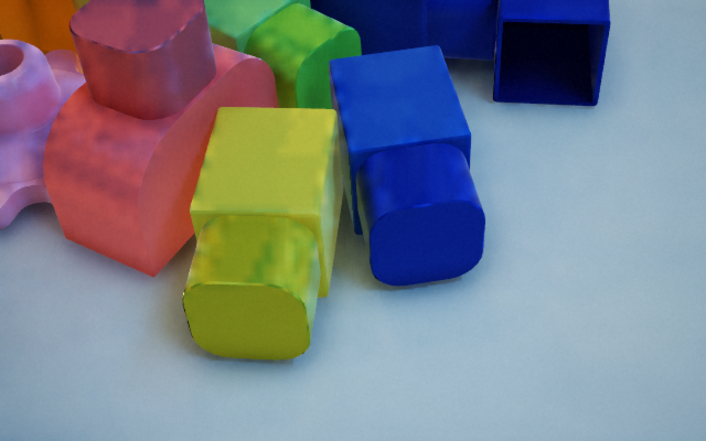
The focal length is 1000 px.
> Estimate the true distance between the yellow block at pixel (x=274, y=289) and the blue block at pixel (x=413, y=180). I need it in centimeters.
4.4 cm
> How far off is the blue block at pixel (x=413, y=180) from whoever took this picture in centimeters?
23.7 cm
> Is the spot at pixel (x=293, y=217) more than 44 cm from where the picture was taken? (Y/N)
N
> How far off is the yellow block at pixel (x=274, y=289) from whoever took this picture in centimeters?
21.8 cm
